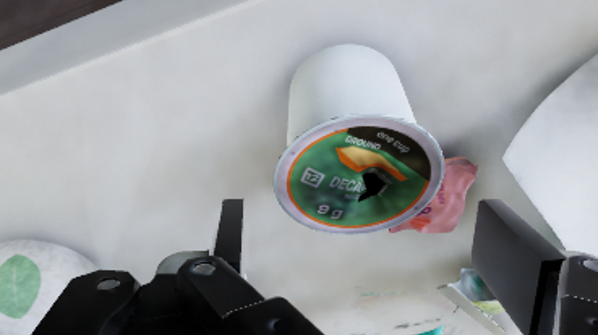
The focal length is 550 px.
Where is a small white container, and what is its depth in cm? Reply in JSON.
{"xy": [360, 162], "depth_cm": 15.9}
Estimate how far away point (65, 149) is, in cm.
21.4
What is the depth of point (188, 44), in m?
0.183
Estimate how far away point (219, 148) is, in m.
0.215
